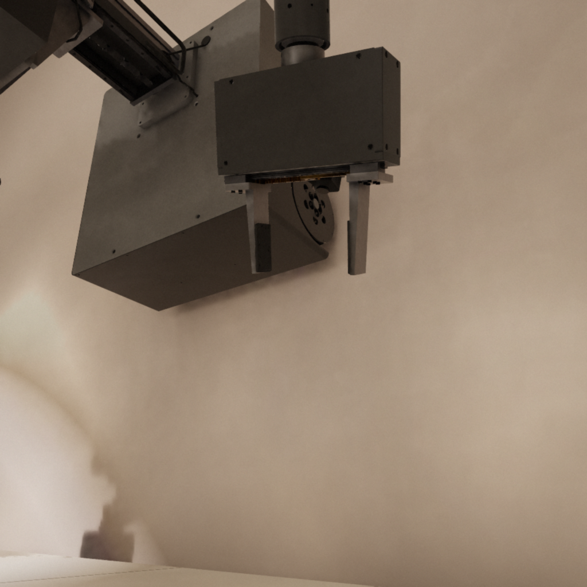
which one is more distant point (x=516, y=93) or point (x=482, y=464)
Point (x=516, y=93)
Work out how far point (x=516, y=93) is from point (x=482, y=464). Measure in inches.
29.9 inches
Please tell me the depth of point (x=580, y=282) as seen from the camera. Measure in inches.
35.5 inches
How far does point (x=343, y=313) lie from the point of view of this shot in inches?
45.3 inches
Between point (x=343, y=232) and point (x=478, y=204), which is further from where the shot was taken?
Point (x=343, y=232)
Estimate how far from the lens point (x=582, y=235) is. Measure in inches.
36.5 inches
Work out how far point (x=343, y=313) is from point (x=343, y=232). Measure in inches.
8.0 inches
